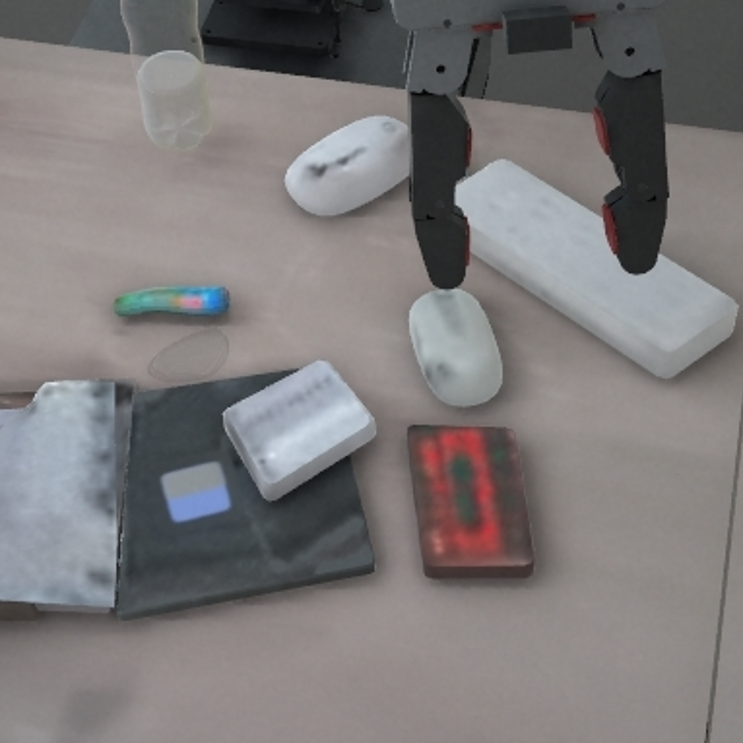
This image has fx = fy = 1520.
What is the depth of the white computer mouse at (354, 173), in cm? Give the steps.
True size ≈ 6.9 cm
Edge pixels: (333, 132), (368, 201)
Apparent size = √((368 − 333)² + (201 − 132)²) = 77 px
Depth = focal length × true size ÷ apparent size = 1520 × 6.9 ÷ 77 = 136.2 cm
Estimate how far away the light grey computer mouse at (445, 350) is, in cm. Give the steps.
True size ≈ 5.8 cm
Edge pixels: (417, 360), (492, 335)
Apparent size = √((492 − 417)² + (360 − 335)²) = 79 px
Depth = focal length × true size ÷ apparent size = 1520 × 5.8 ÷ 79 = 111.6 cm
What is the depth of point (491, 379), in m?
1.10
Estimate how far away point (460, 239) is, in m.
1.03
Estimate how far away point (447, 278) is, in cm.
104.6
